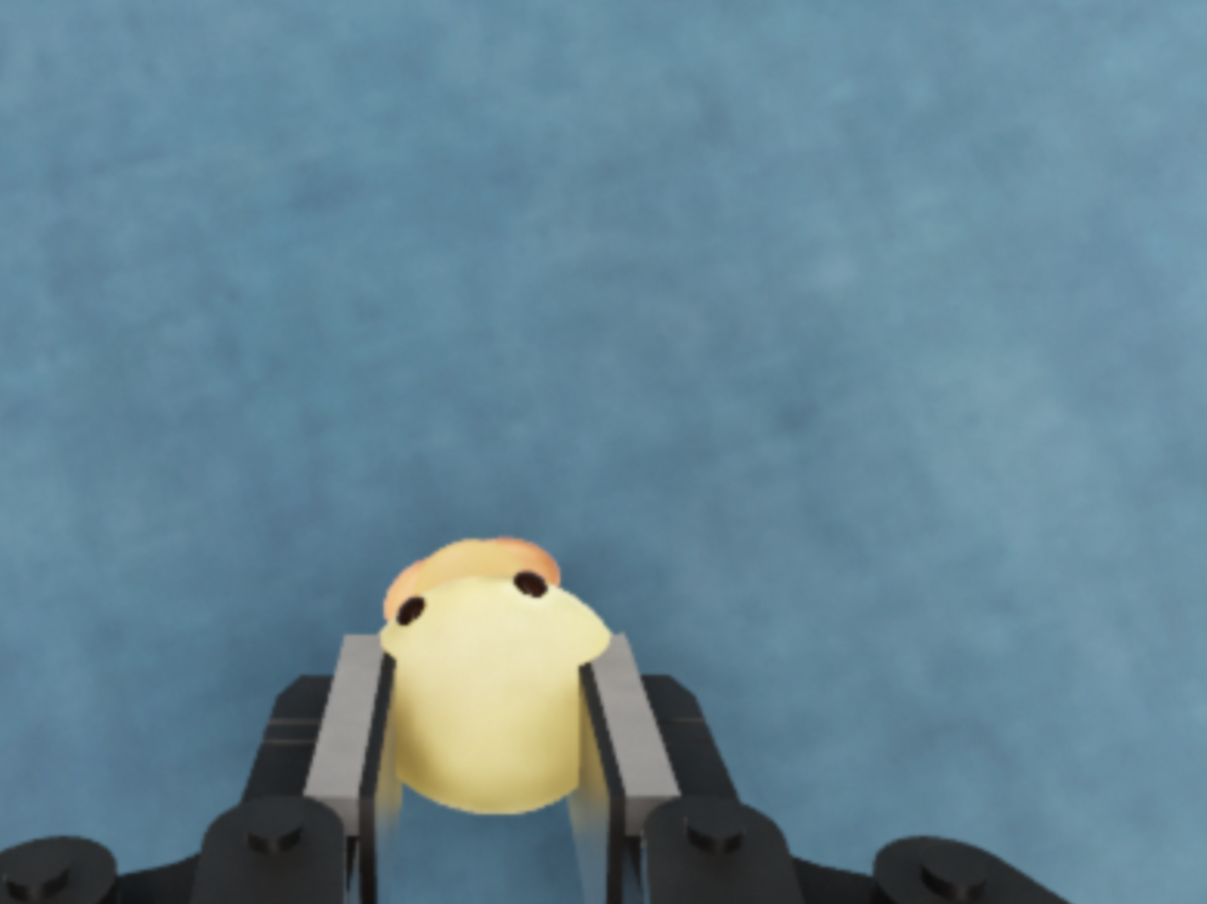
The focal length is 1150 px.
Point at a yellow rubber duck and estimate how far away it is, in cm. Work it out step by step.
Pixel: (490, 704)
Edges: (495, 539), (495, 813)
Size in the image = 813 - 539 = 274 px
Physical size ≈ 3.2 cm
Distance from the camera = focal length × physical size / size in the image = 1150 × 3.2 / 274 = 13.4 cm
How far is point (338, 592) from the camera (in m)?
0.190
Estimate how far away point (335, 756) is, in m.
0.112
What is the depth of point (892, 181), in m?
0.197
